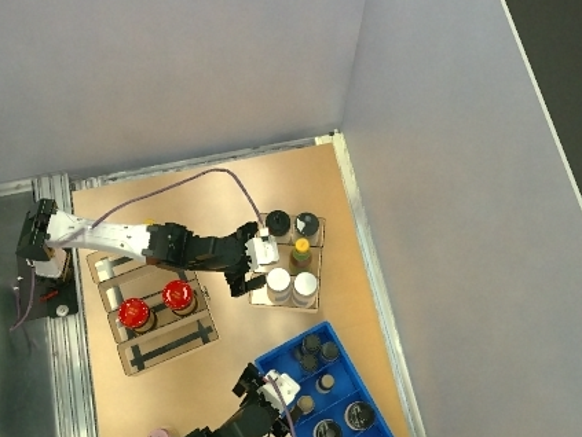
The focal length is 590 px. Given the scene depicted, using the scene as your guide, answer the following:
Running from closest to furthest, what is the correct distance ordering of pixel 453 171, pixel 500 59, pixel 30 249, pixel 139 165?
pixel 500 59 → pixel 453 171 → pixel 30 249 → pixel 139 165

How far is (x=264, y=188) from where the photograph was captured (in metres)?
1.600

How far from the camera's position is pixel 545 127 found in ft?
2.093

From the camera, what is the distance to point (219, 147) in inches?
64.98

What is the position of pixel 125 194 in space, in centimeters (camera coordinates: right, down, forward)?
(-43.8, -6.4, 158.8)

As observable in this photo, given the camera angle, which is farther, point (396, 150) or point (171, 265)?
point (396, 150)

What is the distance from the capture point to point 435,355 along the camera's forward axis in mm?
1204

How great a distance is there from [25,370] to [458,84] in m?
1.190

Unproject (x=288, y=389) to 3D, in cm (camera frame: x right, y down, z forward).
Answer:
(-0.5, 30.7, 106.1)

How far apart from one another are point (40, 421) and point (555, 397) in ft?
3.789

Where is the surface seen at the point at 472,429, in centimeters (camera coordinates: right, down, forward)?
(32.9, 38.3, 106.0)

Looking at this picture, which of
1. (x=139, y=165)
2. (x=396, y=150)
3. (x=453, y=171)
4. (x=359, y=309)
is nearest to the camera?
(x=453, y=171)

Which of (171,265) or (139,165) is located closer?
(171,265)

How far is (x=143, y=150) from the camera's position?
5.185 feet

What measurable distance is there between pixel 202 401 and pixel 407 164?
0.745m

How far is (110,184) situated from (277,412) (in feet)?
2.664

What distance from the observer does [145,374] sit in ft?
4.694

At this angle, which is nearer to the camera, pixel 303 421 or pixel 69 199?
pixel 303 421

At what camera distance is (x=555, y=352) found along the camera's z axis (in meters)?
0.706

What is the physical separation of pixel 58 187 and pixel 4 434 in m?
0.619

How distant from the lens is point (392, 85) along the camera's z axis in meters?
1.149

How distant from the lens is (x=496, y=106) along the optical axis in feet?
2.440

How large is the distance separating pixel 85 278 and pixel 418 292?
83.1 cm
